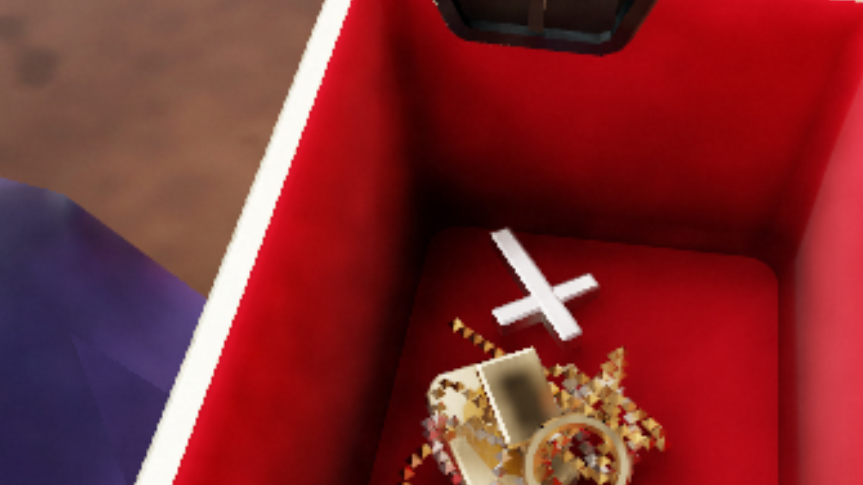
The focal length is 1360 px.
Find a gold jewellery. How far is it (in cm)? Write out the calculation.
Location: (521, 380)
Edge pixels: (434, 415), (630, 480)
Apparent span = √((630 − 434)² + (480 − 415)²) = 206 px
True span ≈ 2.3 cm
Distance from the camera = focal length × true span / apparent span = 1360 × 2.3 / 206 = 15.2 cm
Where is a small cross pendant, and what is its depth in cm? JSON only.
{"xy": [560, 328], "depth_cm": 16.4}
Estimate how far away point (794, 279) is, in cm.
17.1
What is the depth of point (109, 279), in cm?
16.3
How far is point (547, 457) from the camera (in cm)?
14.6
